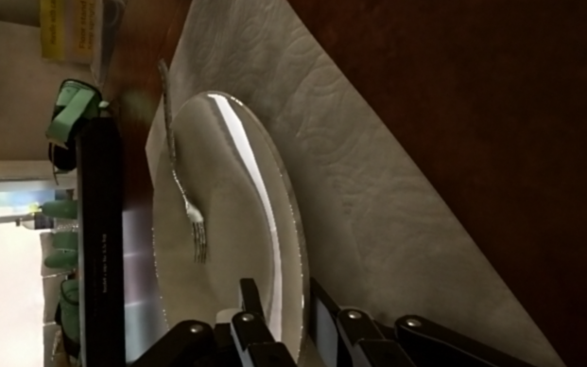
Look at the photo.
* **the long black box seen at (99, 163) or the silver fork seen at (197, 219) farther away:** The long black box
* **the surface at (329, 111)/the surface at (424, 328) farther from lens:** The surface at (329, 111)
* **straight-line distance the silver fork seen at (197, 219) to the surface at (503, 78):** 228 millimeters
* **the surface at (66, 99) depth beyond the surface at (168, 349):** 452 millimeters
